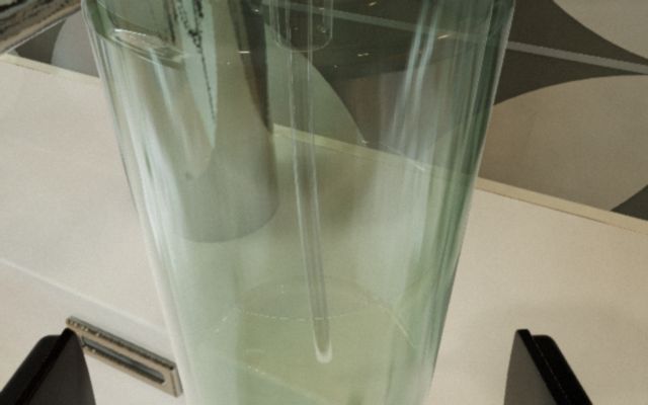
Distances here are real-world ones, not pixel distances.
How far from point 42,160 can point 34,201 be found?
0.104 ft

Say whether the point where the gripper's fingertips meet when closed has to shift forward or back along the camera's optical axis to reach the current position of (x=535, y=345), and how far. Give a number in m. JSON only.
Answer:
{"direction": "back", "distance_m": 0.021}

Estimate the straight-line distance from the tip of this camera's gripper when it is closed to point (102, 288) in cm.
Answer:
10.1

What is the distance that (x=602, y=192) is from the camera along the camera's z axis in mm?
220

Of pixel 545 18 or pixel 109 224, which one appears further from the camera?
pixel 109 224

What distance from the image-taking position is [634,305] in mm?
189

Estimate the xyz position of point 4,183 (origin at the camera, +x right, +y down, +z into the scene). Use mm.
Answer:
(-139, -8, 240)

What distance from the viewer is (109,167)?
250mm

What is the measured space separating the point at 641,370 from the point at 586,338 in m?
0.017

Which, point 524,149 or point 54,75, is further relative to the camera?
point 54,75

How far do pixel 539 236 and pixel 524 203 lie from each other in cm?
2.1

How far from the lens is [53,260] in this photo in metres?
0.204

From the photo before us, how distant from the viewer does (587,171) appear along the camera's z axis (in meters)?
0.217

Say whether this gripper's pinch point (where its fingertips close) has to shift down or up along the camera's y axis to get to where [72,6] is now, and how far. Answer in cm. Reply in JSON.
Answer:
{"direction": "up", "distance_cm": 7.1}

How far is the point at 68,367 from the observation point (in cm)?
10.3

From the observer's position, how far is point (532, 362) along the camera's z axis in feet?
0.323

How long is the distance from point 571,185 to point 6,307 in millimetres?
236

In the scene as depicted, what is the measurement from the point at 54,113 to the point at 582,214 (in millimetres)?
259

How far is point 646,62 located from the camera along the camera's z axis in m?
0.186

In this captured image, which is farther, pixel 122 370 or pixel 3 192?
pixel 3 192

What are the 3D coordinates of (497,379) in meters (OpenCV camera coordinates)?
(0.053, 0.053, 0.167)

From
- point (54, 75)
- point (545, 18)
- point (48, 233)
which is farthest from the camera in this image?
point (54, 75)

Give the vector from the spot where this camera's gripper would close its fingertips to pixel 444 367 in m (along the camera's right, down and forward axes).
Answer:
(0.043, 0.022, 0.047)

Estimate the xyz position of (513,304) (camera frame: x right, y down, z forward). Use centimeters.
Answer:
(6.5, 3.5, 18.9)

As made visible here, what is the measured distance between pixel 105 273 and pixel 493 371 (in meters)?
0.137

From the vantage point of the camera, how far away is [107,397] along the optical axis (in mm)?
230

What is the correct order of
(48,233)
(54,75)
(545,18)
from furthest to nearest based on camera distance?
(54,75)
(48,233)
(545,18)
